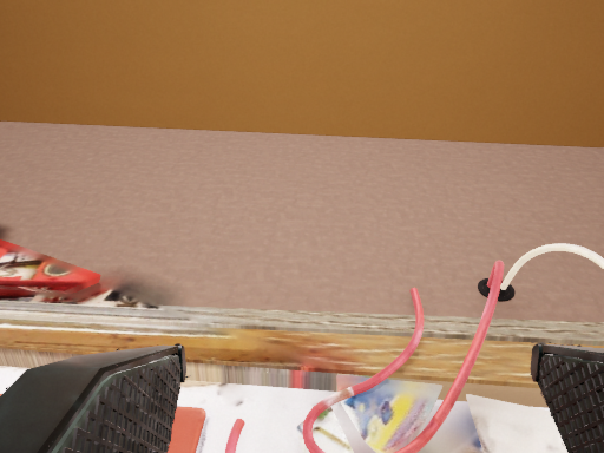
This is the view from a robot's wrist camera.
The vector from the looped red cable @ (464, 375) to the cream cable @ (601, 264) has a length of 8.0 cm.
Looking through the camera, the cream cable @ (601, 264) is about 23.7 cm away.
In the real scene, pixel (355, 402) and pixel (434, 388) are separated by 4.5 cm, point to point.
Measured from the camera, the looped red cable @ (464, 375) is 25.3 cm away.
